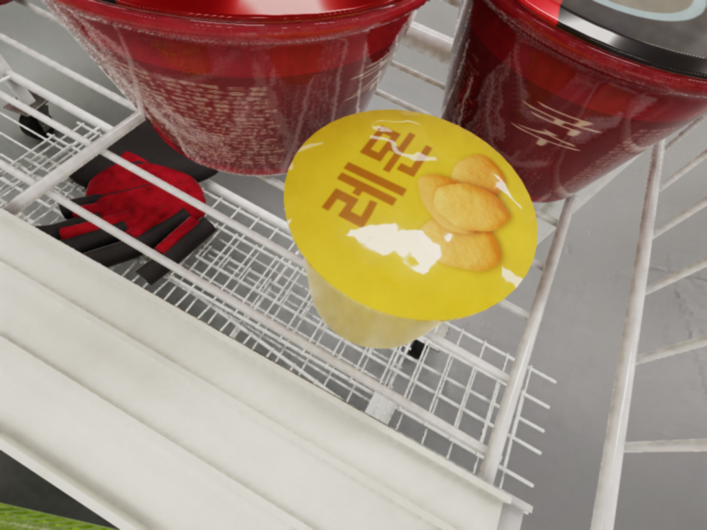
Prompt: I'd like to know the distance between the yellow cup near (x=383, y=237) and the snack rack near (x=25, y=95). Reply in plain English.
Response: Between the yellow cup near (x=383, y=237) and the snack rack near (x=25, y=95), the distance is 72 cm.

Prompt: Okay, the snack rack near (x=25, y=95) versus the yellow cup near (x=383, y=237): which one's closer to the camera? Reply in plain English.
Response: Comparing the snack rack near (x=25, y=95) with the yellow cup near (x=383, y=237), the nearer to the camera is the yellow cup.

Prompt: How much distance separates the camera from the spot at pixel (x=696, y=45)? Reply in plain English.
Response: The distance from the camera to the spot at pixel (x=696, y=45) is 8 cm.

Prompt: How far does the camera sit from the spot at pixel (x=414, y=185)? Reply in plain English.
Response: Looking through the camera, the spot at pixel (x=414, y=185) is about 7 cm away.

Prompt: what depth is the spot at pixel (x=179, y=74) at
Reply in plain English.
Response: From where the picture was taken, the spot at pixel (x=179, y=74) is about 8 cm away.

